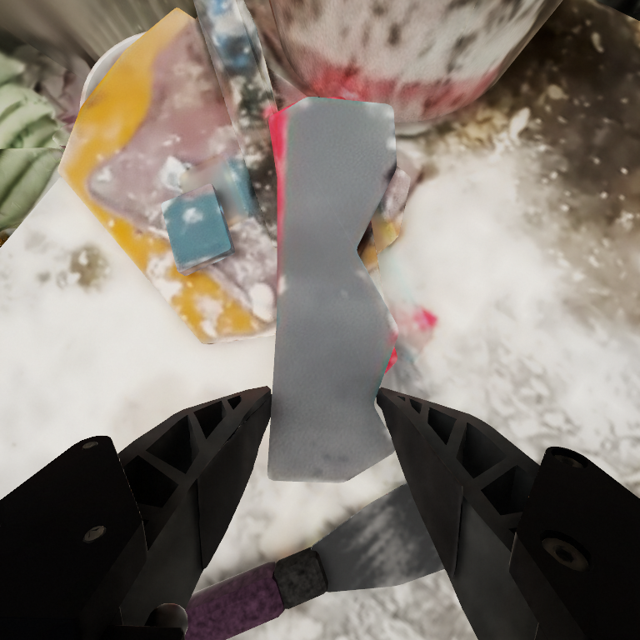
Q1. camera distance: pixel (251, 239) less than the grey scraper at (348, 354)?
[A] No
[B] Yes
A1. A

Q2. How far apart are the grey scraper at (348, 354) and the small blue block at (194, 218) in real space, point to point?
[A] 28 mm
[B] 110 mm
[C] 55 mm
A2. B

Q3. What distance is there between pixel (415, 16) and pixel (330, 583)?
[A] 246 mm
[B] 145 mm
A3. A

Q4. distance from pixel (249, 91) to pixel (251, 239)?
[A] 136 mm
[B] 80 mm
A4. B

